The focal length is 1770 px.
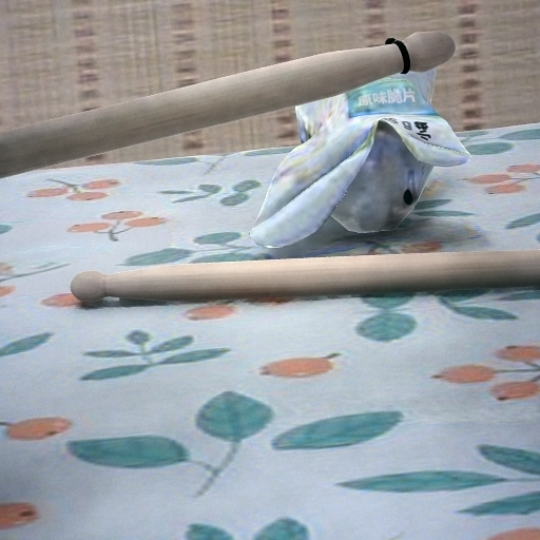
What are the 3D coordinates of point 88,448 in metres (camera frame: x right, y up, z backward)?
(-0.060, -0.059, -0.579)

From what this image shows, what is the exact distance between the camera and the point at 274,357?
0.662 metres

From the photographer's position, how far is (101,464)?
1.854 feet

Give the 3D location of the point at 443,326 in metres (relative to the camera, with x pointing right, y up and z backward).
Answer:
(0.067, -0.022, -0.683)

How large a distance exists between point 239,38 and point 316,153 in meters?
0.406

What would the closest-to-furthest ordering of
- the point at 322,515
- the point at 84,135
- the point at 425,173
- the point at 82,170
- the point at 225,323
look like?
1. the point at 322,515
2. the point at 84,135
3. the point at 225,323
4. the point at 425,173
5. the point at 82,170

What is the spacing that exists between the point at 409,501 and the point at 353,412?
0.083m

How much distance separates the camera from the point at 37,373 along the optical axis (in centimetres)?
66.5

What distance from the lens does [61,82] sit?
3.879 ft

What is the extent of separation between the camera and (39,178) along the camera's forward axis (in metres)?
1.027

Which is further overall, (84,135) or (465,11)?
(465,11)

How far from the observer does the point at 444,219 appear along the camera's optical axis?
33.82 inches

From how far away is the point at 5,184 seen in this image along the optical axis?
40.35 inches

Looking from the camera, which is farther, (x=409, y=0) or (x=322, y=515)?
(x=409, y=0)

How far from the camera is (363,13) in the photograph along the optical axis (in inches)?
48.02

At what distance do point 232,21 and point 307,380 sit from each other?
60.5 centimetres

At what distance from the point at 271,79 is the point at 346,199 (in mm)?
238
